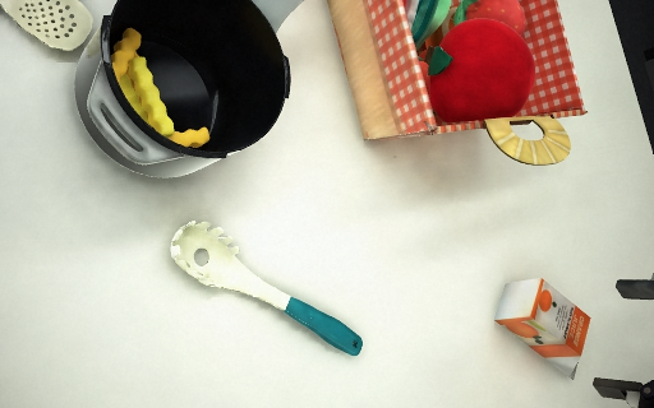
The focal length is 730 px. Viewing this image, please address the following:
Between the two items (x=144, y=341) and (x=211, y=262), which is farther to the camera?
(x=211, y=262)

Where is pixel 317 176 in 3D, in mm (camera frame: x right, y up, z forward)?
(-7, 21, 556)

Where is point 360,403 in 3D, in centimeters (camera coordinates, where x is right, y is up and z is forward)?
(2.5, -14.7, 53.6)

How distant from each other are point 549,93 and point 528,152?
110mm

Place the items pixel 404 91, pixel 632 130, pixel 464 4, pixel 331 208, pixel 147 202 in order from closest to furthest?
1. pixel 147 202
2. pixel 404 91
3. pixel 331 208
4. pixel 464 4
5. pixel 632 130

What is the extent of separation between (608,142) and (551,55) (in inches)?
8.11

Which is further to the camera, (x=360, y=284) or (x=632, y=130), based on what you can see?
(x=632, y=130)

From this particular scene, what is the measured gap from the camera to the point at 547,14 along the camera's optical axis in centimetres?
60.7

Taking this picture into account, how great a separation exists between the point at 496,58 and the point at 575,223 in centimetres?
25.6

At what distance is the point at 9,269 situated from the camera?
423 mm

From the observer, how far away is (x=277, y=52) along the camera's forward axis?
461 millimetres

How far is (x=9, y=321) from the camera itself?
1.371 ft

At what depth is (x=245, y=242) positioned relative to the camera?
511 millimetres

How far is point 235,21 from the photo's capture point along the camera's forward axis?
472mm

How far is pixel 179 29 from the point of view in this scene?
0.499 m

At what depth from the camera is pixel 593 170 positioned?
2.449 ft
